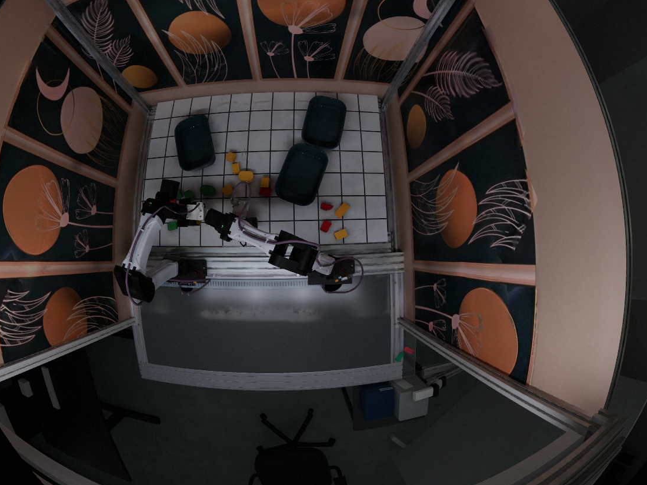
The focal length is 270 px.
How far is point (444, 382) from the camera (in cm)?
101.5
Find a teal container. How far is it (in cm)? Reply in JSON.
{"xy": [318, 114], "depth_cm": 116.5}
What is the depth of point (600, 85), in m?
0.81
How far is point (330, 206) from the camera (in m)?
1.10
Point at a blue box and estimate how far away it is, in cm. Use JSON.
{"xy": [377, 401], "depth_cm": 98.4}
